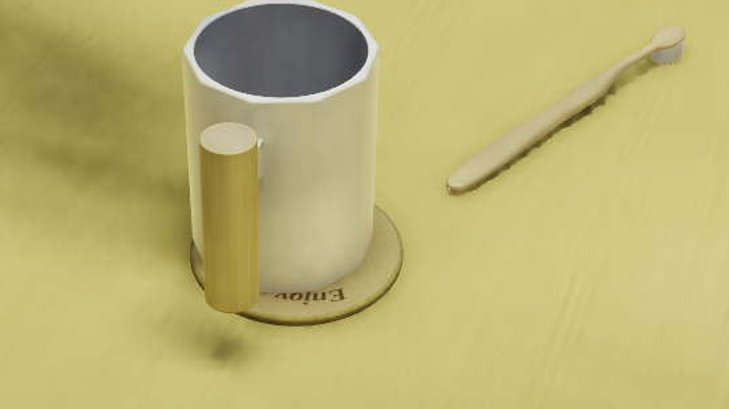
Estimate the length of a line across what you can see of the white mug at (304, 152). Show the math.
Physical size ≈ 8.2 cm
Edge pixels: (188, 159), (375, 148)
Apparent size = sqrt((375 - 188)^2 + (159 - 148)^2) = 187 px
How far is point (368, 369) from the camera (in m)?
0.658
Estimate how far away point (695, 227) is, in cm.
74.3
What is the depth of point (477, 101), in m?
0.821
